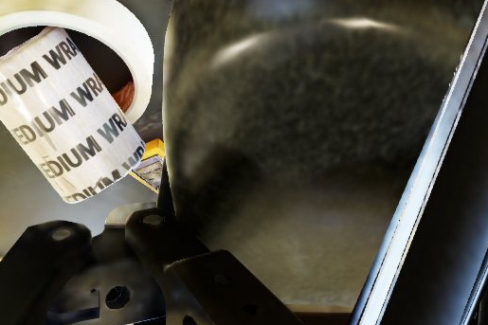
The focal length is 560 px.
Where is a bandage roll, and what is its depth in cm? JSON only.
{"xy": [30, 98], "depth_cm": 25.3}
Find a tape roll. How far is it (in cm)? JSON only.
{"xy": [59, 1], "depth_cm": 25.6}
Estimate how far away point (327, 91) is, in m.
0.081
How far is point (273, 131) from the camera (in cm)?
8.8
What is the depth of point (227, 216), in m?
0.106
